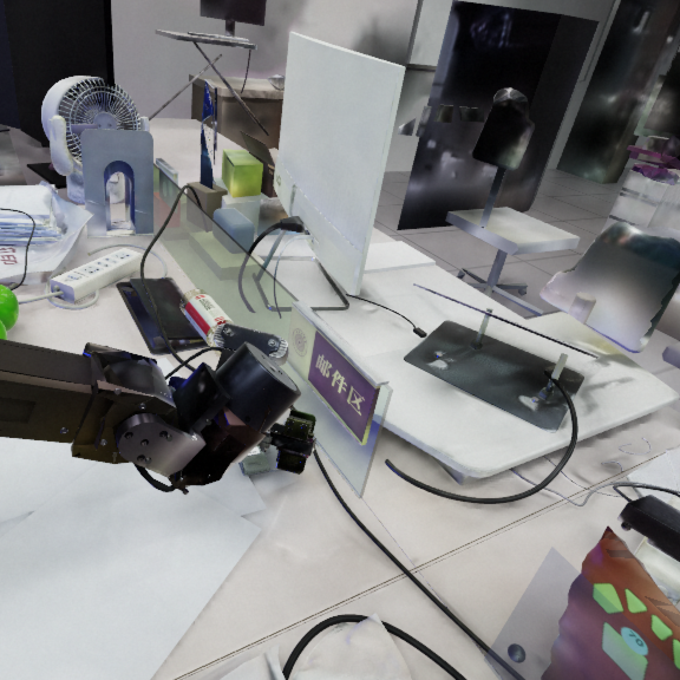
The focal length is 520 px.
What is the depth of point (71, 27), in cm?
132.7
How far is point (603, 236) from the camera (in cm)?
105.0
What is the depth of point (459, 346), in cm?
86.7
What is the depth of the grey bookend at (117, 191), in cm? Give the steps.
Actual span ≈ 24.0 cm
Edge pixels: (116, 130), (118, 237)
Span in pixels = √((118 − 116)² + (237 − 130)²) = 107 px
Depth = focal length × actual span ÷ span in pixels = 520 × 24.0 ÷ 107 = 116.6 cm
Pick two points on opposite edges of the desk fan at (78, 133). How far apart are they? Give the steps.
Actual span ≈ 26.4 cm
Edge pixels: (52, 162), (120, 87)
Span in pixels = √((120 − 52)² + (162 − 87)²) = 101 px
